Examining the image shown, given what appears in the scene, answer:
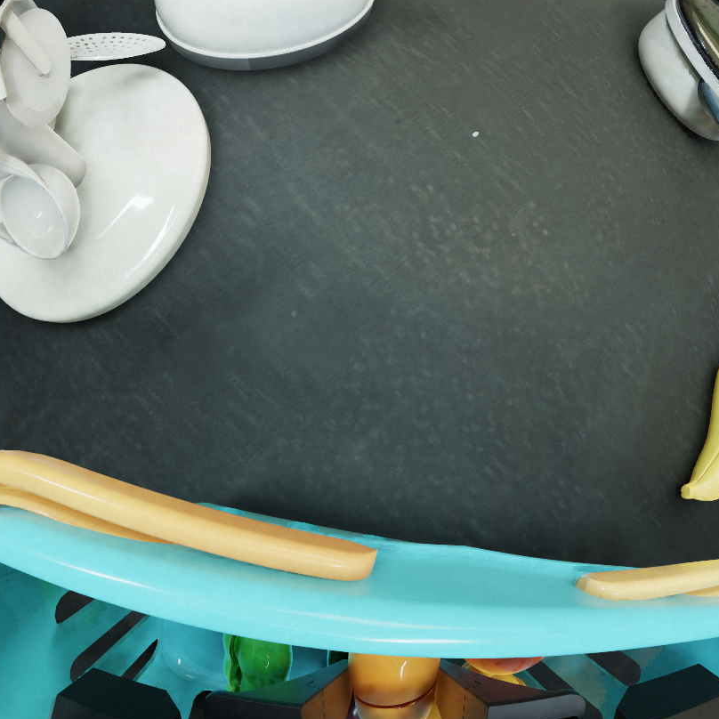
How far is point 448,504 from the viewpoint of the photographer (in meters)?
0.189

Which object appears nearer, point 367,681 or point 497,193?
point 367,681

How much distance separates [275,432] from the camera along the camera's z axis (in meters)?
0.182

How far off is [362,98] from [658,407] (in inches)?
9.16

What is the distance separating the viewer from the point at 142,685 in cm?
8.3

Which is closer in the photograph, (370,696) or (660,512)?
(370,696)

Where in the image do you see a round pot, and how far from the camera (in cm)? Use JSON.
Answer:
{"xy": [697, 93], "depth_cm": 17.3}

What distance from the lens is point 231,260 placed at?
0.181m

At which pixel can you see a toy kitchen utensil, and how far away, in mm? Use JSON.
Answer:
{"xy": [41, 37], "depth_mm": 77}

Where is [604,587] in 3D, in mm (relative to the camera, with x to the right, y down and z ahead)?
(49, 46, 68)

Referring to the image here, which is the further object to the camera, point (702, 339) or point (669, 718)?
point (702, 339)

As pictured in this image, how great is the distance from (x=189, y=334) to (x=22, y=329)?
0.315ft

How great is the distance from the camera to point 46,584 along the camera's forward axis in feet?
0.282

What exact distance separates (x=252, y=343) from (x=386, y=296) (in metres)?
0.062

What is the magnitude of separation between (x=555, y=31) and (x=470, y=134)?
0.397ft

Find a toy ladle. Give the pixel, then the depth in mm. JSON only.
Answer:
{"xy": [28, 206], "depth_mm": 133}

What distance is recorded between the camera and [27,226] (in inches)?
5.34

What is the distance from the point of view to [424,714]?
4.79 inches

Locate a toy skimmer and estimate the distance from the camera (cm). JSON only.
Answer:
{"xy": [79, 48], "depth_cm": 12.4}

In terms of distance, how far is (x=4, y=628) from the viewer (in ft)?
0.220

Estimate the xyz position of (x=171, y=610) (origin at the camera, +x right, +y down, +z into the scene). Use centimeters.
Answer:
(-2.8, 3.6, 5.1)
